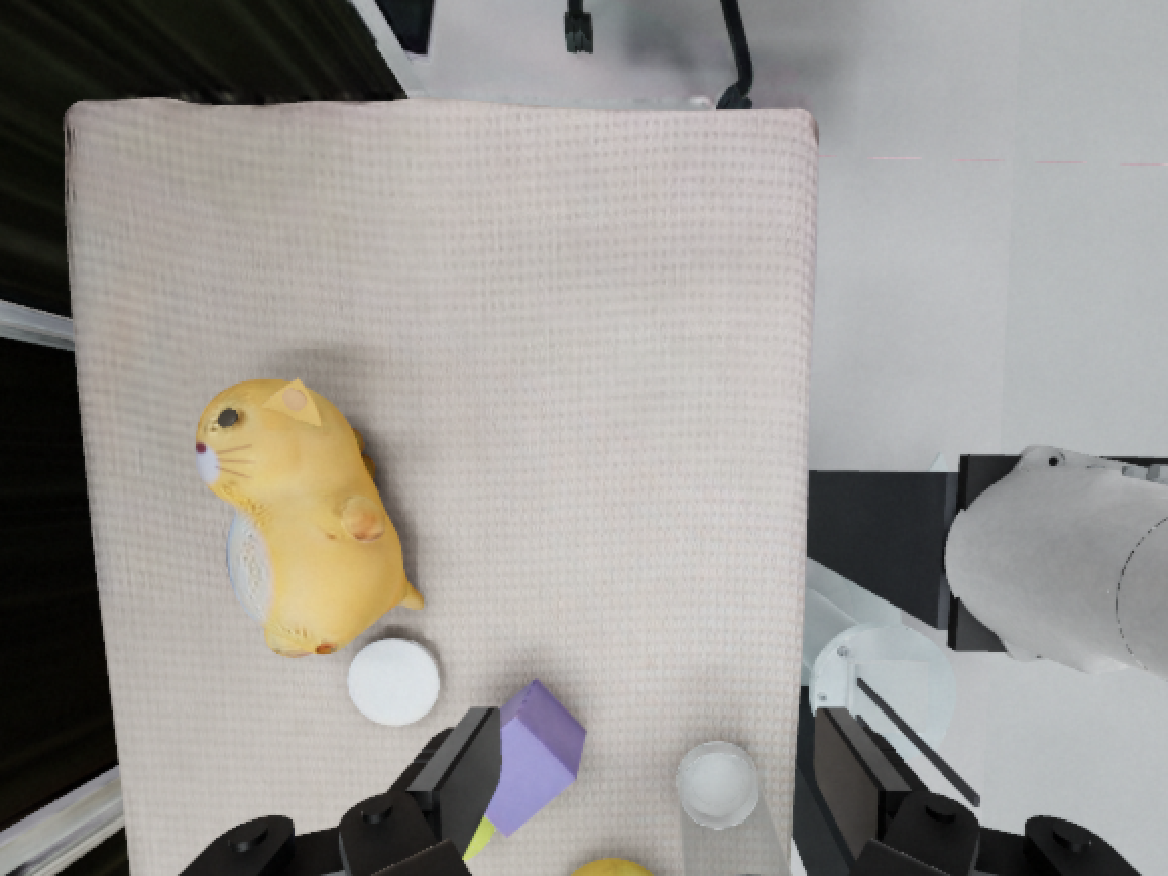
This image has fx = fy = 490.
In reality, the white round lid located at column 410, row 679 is 8cm wide.
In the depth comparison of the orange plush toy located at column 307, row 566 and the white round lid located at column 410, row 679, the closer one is the orange plush toy.
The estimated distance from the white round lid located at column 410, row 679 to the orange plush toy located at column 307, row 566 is 14cm.
